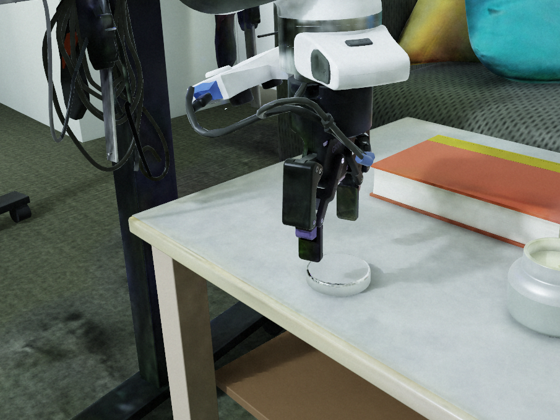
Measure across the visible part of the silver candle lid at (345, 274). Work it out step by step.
True size ≈ 6.2 cm
Opposite edges: (306, 274), (370, 274)
Apparent size = 370 − 306 = 64 px
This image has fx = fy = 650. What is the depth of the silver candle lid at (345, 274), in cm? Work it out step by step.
Distance = focal length × true size ÷ apparent size = 650 × 6.2 ÷ 64 = 63.0 cm
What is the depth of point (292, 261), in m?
0.692
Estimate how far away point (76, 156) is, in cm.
235.8
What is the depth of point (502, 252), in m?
0.688
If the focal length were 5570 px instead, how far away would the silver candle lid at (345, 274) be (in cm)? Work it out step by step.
Distance = focal length × true size ÷ apparent size = 5570 × 6.2 ÷ 64 = 539.6 cm
